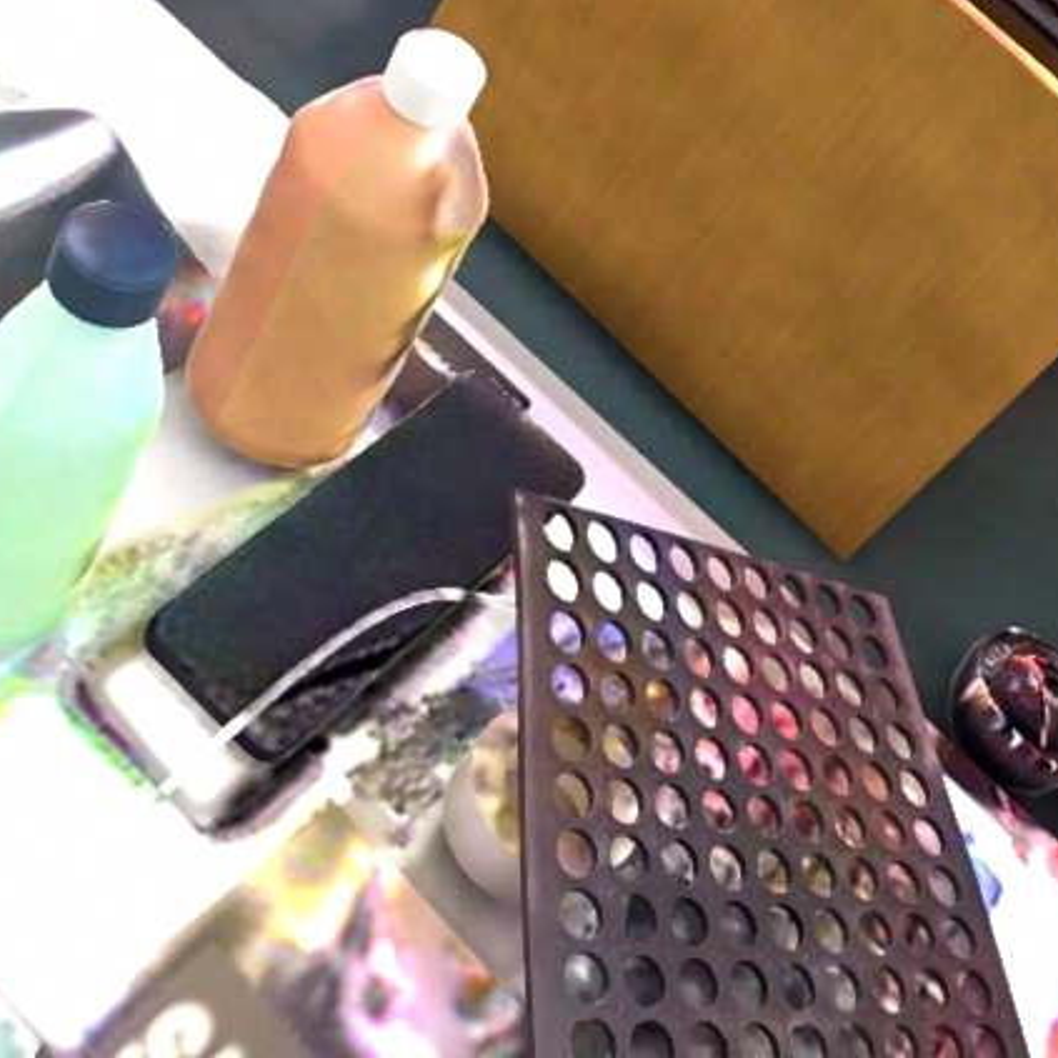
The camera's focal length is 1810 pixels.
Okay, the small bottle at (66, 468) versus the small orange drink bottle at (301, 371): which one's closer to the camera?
The small bottle

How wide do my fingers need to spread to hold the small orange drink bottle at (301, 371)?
6.5 cm

